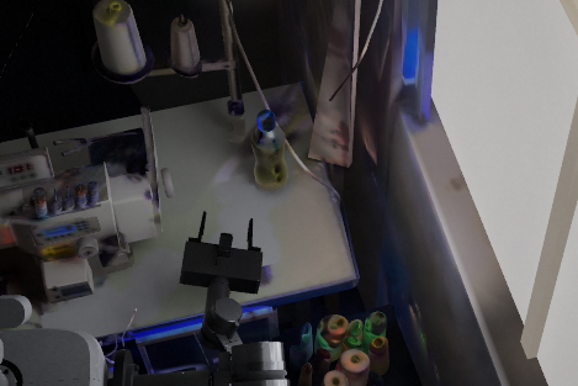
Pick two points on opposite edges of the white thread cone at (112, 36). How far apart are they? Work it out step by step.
True size ≈ 8.8 cm
Edges: (98, 41), (137, 30)
Size in pixels = sqrt((137 - 98)^2 + (41 - 30)^2) = 41 px
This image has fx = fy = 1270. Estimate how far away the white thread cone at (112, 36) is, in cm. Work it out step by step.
Depth = focal length * true size / size in pixels = 1270 * 8.8 / 41 = 272.6 cm
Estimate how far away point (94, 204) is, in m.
2.642
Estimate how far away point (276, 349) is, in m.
2.025
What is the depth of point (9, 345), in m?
1.957
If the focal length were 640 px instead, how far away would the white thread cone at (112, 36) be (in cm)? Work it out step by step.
Depth = focal length * true size / size in pixels = 640 * 8.8 / 41 = 137.4 cm
